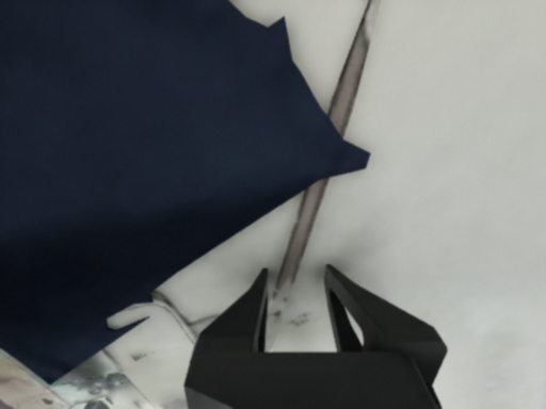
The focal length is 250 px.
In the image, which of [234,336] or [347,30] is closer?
[234,336]

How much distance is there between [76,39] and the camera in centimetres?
9.5

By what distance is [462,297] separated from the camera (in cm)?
17.0

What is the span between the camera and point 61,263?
13.7 cm

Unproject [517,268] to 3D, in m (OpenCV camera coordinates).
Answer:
(0.155, 0.041, 0.160)

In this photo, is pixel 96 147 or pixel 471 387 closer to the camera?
pixel 96 147

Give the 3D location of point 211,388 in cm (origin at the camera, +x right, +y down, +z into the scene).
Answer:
(-1.7, 5.2, 7.2)

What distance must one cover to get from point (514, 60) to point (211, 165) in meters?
0.141

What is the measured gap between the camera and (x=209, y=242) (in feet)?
0.468

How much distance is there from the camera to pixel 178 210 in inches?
4.99

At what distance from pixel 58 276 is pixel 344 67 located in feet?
0.607

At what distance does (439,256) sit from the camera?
6.10 inches

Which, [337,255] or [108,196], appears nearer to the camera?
[108,196]

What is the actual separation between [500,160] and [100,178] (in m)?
0.197

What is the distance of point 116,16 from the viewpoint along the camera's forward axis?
0.308ft

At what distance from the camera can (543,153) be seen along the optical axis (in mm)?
128

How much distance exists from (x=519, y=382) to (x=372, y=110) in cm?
27.0
